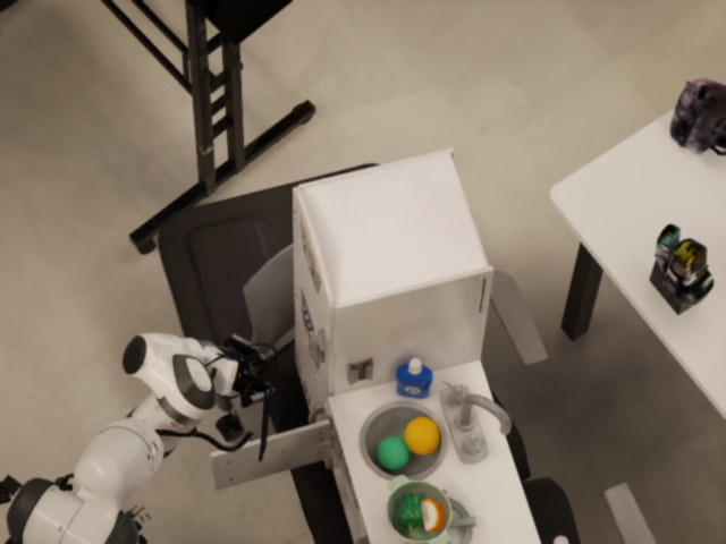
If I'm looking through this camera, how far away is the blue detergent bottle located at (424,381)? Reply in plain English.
That's 4.53 m.
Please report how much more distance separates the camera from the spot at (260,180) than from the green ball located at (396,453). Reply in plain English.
The spot at (260,180) is 1.24 m farther back.
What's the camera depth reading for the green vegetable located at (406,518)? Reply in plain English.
Approximately 4.40 m.
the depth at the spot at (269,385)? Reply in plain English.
Its depth is about 4.37 m.
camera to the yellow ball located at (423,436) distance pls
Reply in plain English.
4.53 m, roughly.
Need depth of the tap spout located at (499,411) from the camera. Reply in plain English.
Roughly 4.41 m from the viewpoint.
